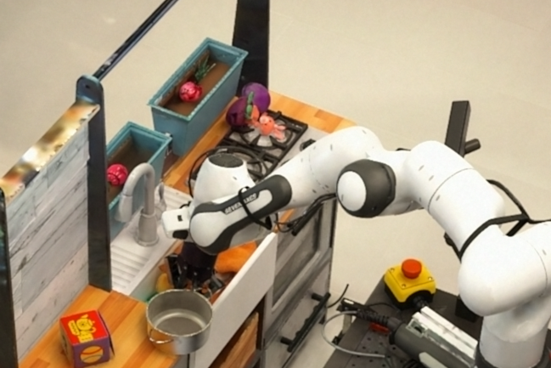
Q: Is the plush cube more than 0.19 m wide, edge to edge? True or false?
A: False.
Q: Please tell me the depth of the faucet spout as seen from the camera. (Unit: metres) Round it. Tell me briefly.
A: In this image, the depth of the faucet spout is roughly 4.4 m.
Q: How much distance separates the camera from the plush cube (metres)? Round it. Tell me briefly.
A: The plush cube has a depth from the camera of 4.2 m.
